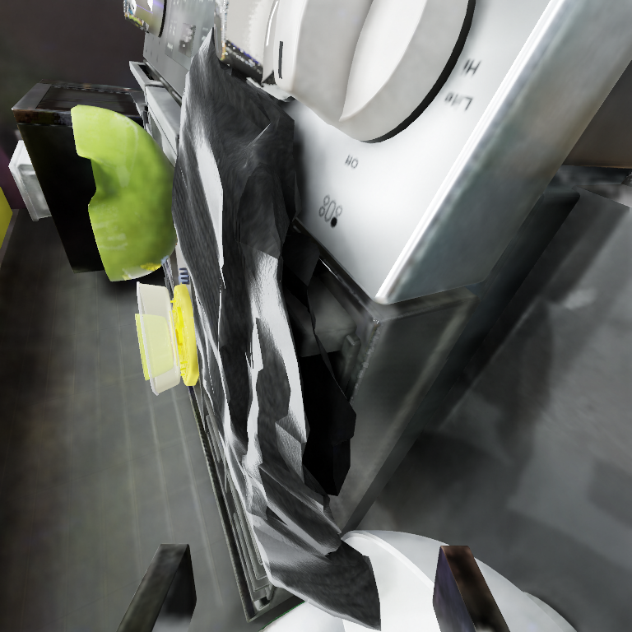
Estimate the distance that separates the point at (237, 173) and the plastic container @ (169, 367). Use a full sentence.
The estimated distance from the plastic container @ (169, 367) to the point at (237, 173) is 0.397 m.
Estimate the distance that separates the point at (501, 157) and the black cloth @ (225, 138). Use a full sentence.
The estimated distance from the black cloth @ (225, 138) to the point at (501, 157) is 0.108 m.
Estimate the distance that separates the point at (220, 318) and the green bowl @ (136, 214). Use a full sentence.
The estimated distance from the green bowl @ (136, 214) to the point at (220, 318) is 0.223 m.
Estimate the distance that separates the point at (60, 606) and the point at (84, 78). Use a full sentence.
The estimated distance from the point at (84, 78) to the point at (60, 606) is 1.401 m.
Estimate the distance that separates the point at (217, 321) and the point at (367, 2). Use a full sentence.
The estimated distance from the point at (367, 2) to the point at (217, 321) is 0.153 m.
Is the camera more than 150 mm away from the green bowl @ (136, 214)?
Yes
